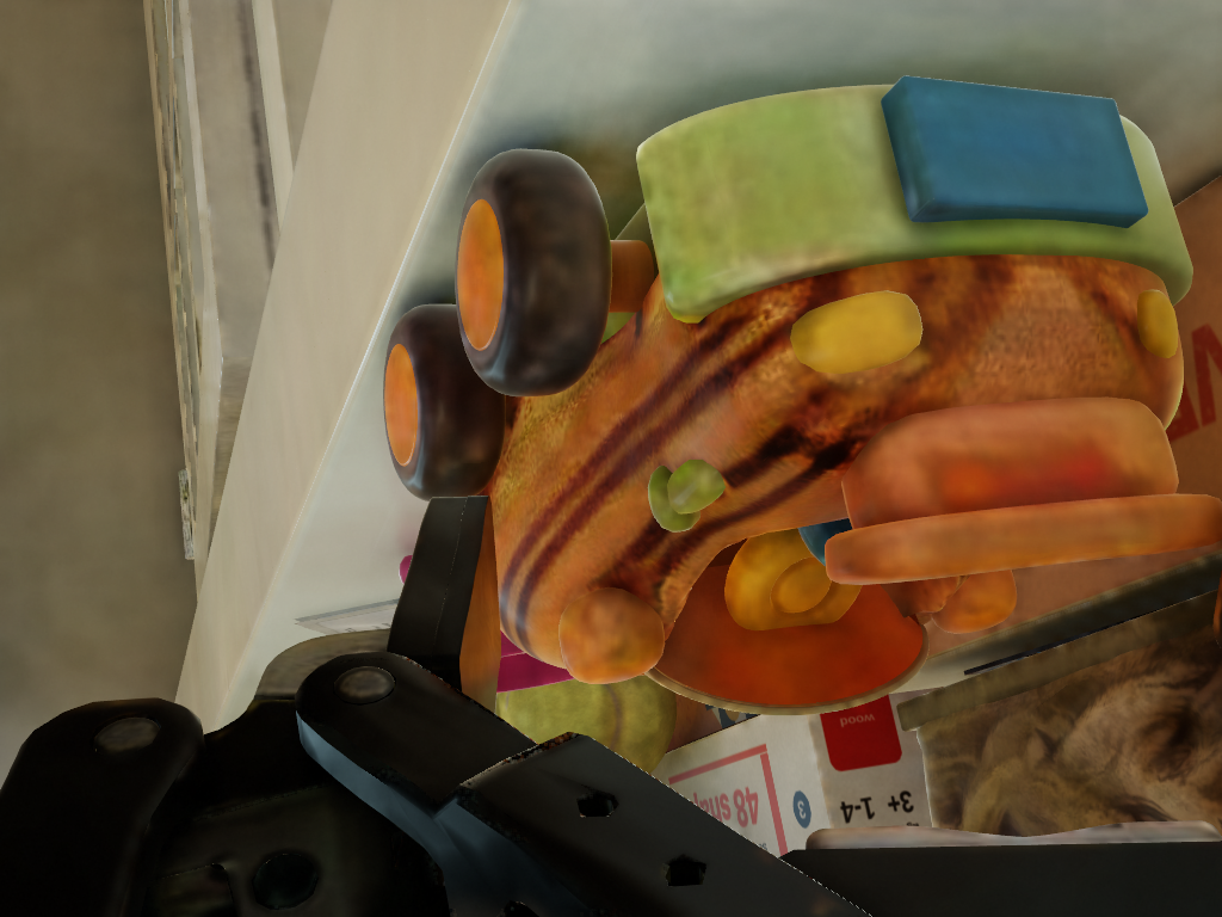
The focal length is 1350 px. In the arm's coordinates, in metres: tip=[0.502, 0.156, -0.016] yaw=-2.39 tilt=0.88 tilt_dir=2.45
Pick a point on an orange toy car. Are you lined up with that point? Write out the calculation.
Orange toy car: at (761, 542)
Spot straight below the gripper: (831, 477)
Gap right in the picture ≈ -0.007 m
Gap up in the picture ≈ -0.018 m
Picture right, in the arm's axes = (cos(yaw), sin(yaw)) = (cos(-2.39), sin(-2.39)) = (-0.731, -0.683)
Picture up, in the arm's axes = (-sin(yaw), cos(yaw)) = (0.683, -0.731)
Move = gap right · picture right + gap up · picture up = -0.007 · (-0.731, -0.683) + (-0.018) · (0.683, -0.731) = (-0.007, 0.018) m
Target = tip + move = (0.502, 0.156) + (-0.007, 0.018) = (0.495, 0.174) m
Distance to move = √((-0.007)² + 0.018²) = 0.019 m
Lined up (within 0.02 m)? 0.019 < 0.02, so yes
